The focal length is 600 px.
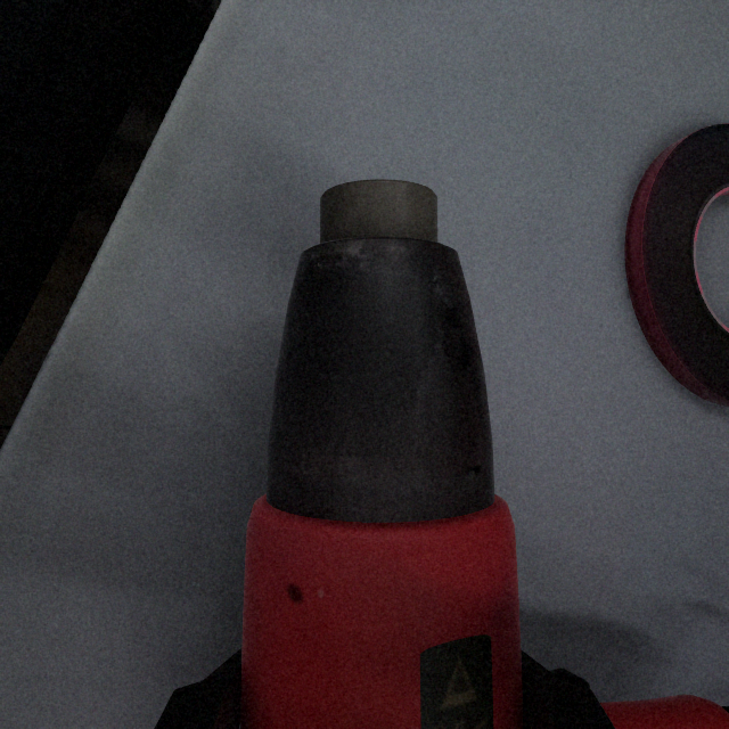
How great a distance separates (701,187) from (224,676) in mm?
292

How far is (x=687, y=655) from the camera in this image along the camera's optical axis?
0.286 m

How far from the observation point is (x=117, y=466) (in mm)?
199

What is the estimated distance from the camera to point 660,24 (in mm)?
303

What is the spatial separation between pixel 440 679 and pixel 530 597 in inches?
5.61

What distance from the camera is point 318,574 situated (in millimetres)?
130

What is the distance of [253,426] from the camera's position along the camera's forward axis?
21.6cm

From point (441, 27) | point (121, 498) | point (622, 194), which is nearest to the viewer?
point (121, 498)

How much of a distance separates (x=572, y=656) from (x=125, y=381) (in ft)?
0.714

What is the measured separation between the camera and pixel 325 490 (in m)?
0.136

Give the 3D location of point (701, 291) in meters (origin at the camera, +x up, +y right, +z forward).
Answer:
(0.035, 0.160, 0.287)

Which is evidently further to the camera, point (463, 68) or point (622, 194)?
point (622, 194)

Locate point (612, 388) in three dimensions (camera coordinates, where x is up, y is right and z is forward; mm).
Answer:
(-11, 115, 278)

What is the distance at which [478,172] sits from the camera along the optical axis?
0.847 ft

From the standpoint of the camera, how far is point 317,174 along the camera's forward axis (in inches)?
9.09

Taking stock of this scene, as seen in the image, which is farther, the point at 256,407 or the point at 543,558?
the point at 543,558

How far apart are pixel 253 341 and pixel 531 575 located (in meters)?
0.153
